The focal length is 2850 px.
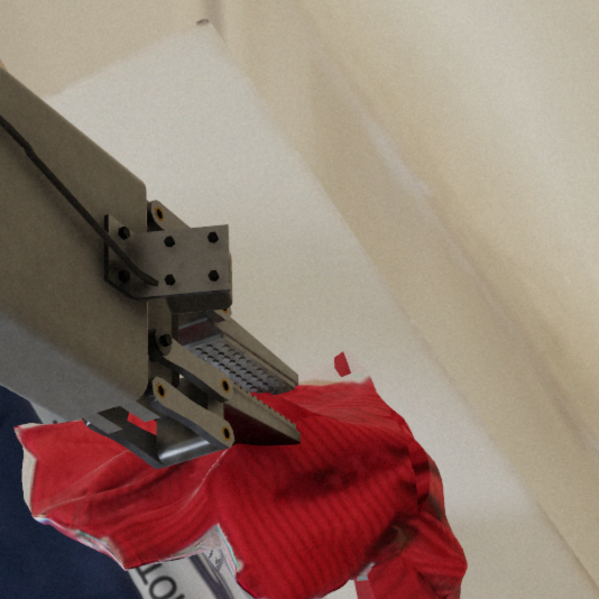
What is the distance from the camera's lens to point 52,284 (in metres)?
0.988

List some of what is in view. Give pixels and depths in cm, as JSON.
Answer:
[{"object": "red ribbed garment", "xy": [94, 494], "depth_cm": 118.6}]

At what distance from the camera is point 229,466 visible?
3.704ft

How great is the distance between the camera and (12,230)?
976 millimetres

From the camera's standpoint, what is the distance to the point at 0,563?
1370 mm

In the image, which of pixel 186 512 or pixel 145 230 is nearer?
pixel 145 230

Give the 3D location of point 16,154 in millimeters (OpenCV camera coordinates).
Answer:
(-98, -50, 992)

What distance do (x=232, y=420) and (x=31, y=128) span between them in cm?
16.2

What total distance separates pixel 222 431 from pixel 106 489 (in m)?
0.130

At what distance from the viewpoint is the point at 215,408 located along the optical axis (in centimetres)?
108.2

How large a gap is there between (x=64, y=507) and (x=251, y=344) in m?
0.116

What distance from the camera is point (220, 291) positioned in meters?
1.027

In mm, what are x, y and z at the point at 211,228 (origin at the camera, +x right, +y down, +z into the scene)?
(-32, -26, 1039)

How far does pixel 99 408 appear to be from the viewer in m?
1.032

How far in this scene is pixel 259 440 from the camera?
1128 mm

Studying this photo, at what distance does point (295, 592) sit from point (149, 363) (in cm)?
12.3
